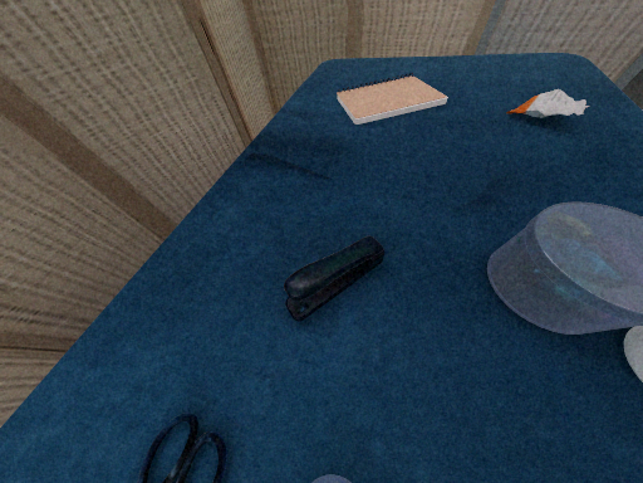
Query: Tell me the distance between the black stapler located at (334,267) and the crumpled wrapper located at (545,102). [cm] Roughly is fine.
Result: 48
Query: closer one? the brown spiral notebook located at (402,97) / the black stapler located at (334,267)
Result: black stapler
Query: dist the scissors located at (185,418) to the brown spiral notebook located at (402,97) (cm)? Roughly is fine.
Result: 62
Query: What distance is the scissors located at (185,418) from the camera at (cm)? Roughly is fine.
Result: 17
Query: Depth to the crumpled wrapper located at (545,102), please. [cm] Roughly is fine.
Result: 34
Query: Let me know the depth of the clear round tub located at (521,269). [cm] Roughly is fine.
Result: 17
Query: Which is farther away in this picture, the surface at (146,473) or the surface at (358,121)?
Result: surface at (358,121)
